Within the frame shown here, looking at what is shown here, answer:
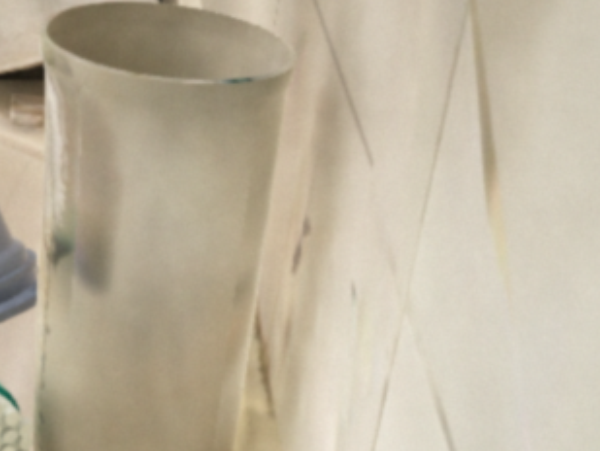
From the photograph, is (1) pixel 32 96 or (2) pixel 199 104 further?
(1) pixel 32 96

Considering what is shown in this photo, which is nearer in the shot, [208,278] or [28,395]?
[208,278]

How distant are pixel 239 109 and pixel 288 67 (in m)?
0.028

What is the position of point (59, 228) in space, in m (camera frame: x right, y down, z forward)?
(-0.086, 0.001, 0.746)

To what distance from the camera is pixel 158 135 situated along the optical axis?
71.3 centimetres

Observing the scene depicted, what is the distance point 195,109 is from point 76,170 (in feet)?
0.167

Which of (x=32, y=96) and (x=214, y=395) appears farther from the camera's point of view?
(x=32, y=96)

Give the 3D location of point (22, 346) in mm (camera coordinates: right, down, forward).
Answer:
(-149, 65, 1124)

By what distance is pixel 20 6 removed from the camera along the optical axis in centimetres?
117.8

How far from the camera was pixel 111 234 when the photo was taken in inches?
28.81

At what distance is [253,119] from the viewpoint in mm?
724

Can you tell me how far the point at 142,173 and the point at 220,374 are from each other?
0.091 m

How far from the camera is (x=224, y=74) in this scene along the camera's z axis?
78.7 cm

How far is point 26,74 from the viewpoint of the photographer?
121.9 centimetres

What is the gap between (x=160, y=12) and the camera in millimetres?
785

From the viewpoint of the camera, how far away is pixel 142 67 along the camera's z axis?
2.593 ft

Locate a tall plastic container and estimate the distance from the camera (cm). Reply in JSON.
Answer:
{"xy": [134, 80], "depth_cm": 70.4}

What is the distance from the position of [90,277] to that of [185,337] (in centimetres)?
4.1
